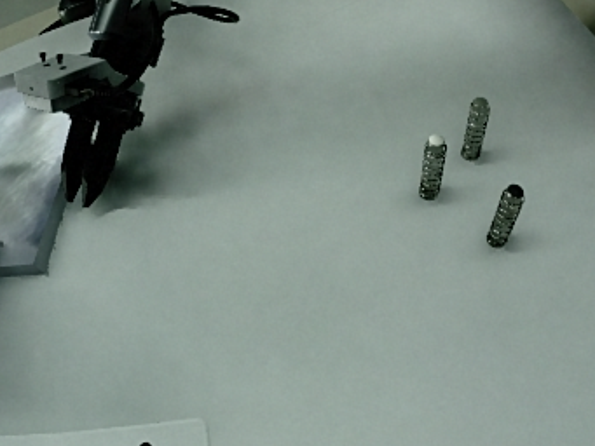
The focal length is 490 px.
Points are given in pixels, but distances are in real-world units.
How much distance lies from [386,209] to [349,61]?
185 millimetres

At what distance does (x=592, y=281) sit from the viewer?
0.308m

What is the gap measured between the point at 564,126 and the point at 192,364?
373 millimetres

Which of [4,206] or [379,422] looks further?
[4,206]

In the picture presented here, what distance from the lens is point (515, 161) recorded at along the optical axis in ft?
1.233

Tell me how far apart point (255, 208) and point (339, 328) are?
12.0cm

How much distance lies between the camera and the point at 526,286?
12.37 inches

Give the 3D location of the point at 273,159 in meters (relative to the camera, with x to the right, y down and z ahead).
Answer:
(-0.021, -0.054, 0.407)

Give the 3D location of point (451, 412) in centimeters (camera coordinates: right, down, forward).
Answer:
(9.6, 11.6, 27.5)

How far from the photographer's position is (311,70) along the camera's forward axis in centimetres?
46.8

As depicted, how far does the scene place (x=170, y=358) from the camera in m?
0.320

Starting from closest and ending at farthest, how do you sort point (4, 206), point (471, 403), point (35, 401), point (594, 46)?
1. point (471, 403)
2. point (35, 401)
3. point (4, 206)
4. point (594, 46)

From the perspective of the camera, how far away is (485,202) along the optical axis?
1.170 feet

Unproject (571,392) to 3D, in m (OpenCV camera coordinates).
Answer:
(0.179, 0.108, 0.268)

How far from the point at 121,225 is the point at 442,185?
0.264m

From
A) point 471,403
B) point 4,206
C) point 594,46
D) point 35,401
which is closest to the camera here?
point 471,403

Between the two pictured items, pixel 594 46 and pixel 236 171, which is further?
pixel 594 46

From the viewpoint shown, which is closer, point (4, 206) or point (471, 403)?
point (471, 403)

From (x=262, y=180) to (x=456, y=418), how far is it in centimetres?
23.6

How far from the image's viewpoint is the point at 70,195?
0.393 metres

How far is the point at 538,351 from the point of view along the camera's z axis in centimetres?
28.7

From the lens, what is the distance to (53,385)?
317mm

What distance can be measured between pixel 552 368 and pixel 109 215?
366mm
